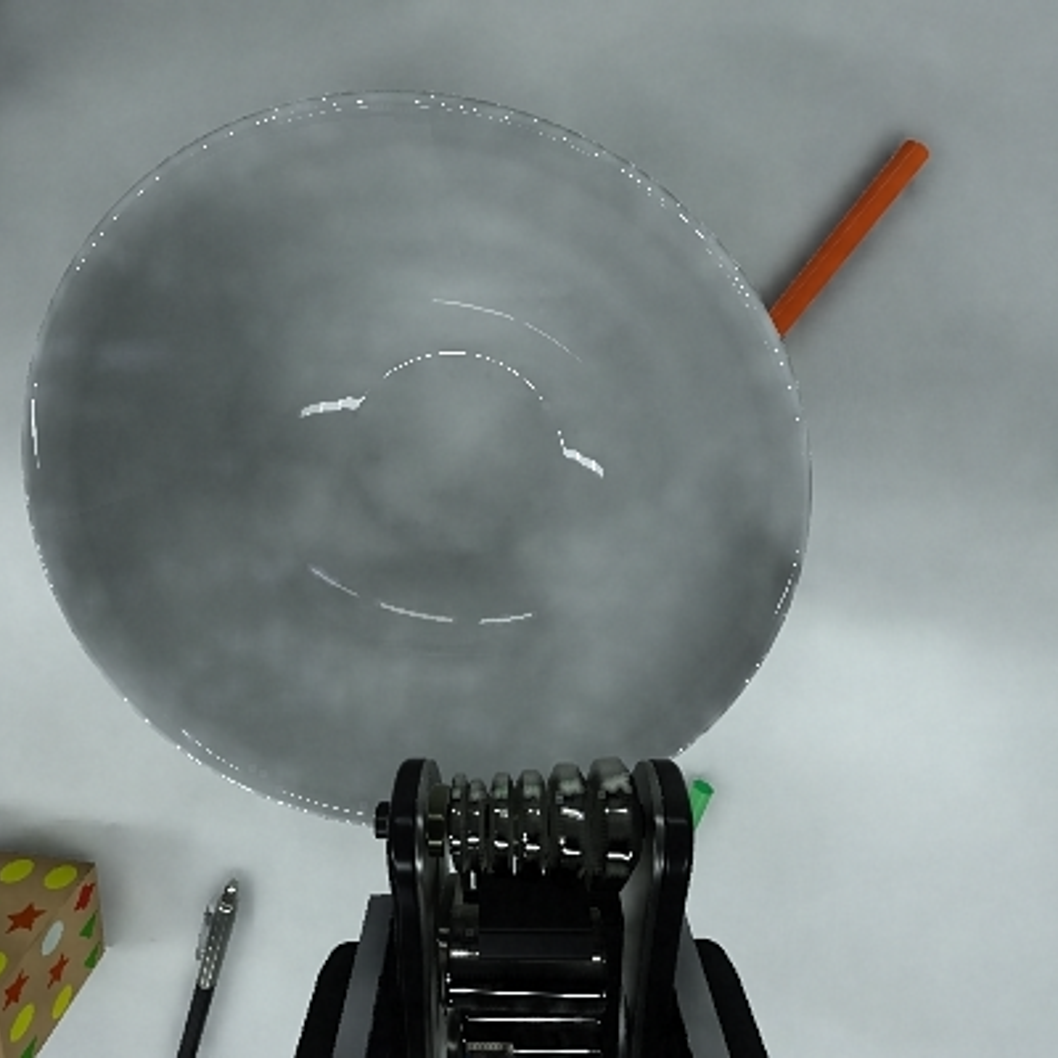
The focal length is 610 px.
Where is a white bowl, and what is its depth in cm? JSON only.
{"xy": [540, 480], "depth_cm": 19.3}
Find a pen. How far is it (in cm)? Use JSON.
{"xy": [191, 1046], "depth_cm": 28.0}
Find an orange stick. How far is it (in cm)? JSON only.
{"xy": [876, 197], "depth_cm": 16.5}
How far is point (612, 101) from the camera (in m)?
0.166
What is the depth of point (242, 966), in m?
0.276
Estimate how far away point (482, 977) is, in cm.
8.3
